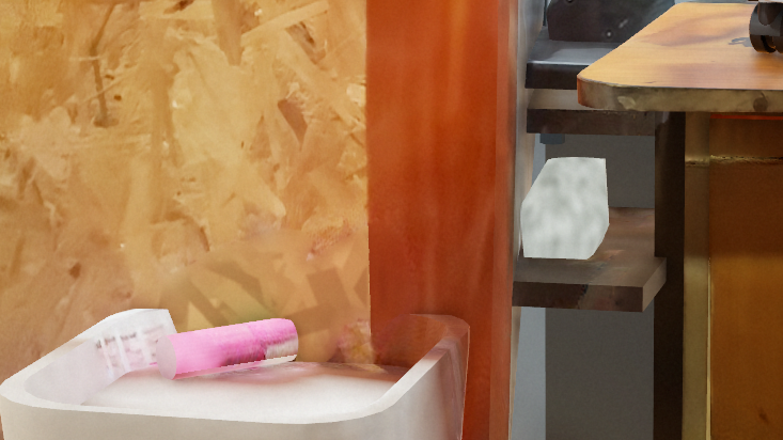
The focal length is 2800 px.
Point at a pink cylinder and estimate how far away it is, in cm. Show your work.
Position in the image: (226, 347)
Endpoints: (155, 359), (297, 337)
Size in pixels = √((297 - 155)² + (359 - 337)²) = 144 px
Actual size ≈ 10.4 cm
Distance from the camera = focal length × actual size / size in pixels = 2800 × 10.4 / 144 = 202.2 cm
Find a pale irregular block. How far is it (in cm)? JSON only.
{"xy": [580, 192], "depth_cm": 221.1}
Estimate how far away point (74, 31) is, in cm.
198.8
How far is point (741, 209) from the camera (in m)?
1.787
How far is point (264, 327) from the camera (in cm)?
199.1
